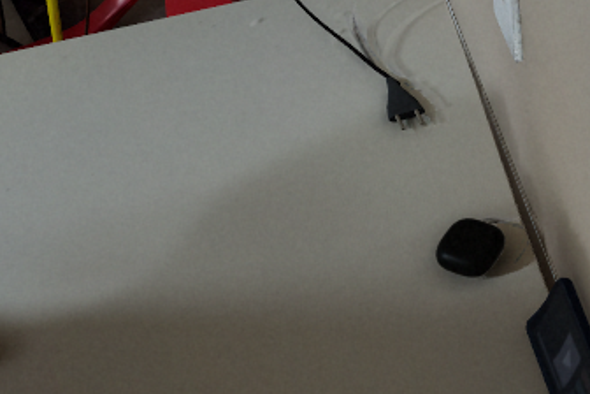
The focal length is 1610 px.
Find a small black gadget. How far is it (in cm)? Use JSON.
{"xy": [480, 254], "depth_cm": 137.5}
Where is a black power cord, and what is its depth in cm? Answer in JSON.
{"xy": [399, 104], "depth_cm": 155.6}
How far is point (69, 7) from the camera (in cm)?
249.3
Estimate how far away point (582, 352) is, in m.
1.250
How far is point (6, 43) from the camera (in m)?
2.505
